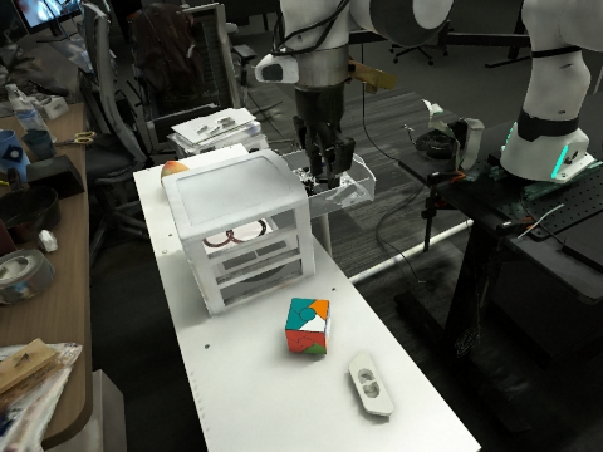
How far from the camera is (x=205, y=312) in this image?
641 mm

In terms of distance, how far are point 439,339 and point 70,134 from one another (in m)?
1.53

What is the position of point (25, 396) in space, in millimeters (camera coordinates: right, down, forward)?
(-444, 276, 639)

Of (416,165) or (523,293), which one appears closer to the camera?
(416,165)

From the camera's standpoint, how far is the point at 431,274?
1.67m

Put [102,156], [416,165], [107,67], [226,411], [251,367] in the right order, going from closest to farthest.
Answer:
1. [226,411]
2. [251,367]
3. [416,165]
4. [107,67]
5. [102,156]

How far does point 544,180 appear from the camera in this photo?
2.727 feet

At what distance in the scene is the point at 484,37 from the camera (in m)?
1.07

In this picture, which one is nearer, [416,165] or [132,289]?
[416,165]

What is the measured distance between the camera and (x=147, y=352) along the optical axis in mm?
1517

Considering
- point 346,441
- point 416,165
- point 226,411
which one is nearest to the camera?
point 346,441

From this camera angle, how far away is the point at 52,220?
0.96m

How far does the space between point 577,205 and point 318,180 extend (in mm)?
617

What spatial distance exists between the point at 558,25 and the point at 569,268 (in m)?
0.47

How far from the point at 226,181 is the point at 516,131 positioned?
67.7 cm

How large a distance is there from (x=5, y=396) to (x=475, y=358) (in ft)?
4.40

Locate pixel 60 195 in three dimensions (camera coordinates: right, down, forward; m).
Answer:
(-0.655, -0.084, 1.076)

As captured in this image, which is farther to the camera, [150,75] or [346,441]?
[150,75]

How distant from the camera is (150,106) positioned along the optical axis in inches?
75.55

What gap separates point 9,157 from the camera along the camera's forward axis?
3.633 ft

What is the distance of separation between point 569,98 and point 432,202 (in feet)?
1.20

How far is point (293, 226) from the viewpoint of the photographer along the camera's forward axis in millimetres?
598

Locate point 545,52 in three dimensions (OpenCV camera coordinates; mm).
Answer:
(493, -350, 721)
